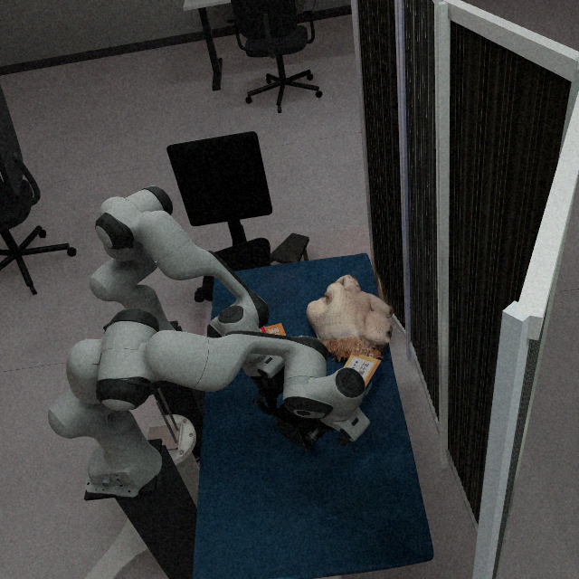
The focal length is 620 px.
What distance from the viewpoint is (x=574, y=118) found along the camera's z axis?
808 mm

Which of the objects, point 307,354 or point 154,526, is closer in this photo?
point 307,354

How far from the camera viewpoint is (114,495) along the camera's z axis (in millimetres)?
1721

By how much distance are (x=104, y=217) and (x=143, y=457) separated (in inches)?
26.08

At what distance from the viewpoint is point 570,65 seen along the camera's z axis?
93.8 cm

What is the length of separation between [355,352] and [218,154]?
119.5cm

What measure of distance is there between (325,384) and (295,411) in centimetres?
9.4

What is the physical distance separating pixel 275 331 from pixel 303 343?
65.2cm

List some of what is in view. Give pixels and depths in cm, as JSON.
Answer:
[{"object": "beige fringed cloth", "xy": [362, 317], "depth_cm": 196.9}]

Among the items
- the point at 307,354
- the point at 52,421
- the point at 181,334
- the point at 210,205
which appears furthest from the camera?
the point at 210,205

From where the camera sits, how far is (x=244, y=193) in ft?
9.211

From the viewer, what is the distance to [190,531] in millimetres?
1972

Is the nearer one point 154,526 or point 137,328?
point 137,328

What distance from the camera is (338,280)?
2163 millimetres

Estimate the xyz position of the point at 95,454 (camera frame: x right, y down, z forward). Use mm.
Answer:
(-547, 466, 1736)

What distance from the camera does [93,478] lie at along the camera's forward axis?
172.0cm

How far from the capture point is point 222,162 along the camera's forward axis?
106.16 inches

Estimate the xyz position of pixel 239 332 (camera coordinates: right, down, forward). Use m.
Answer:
(-0.109, 0.093, 1.334)
